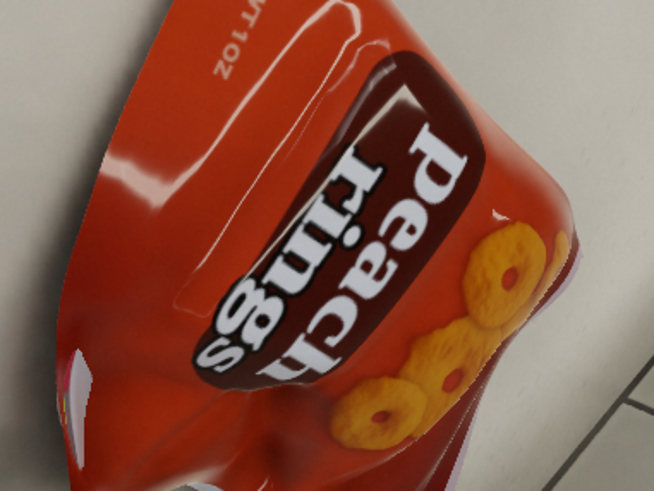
distance the red snack bag seen at [347, 170] to the point at [606, 30]: 20.2 cm
the red snack bag seen at [347, 170] range from camera: 16.9 cm
the point at [517, 182] depth estimate: 19.6 cm
the point at [59, 325] camera depth: 15.0 cm
the point at [105, 299] range from camera: 15.9 cm
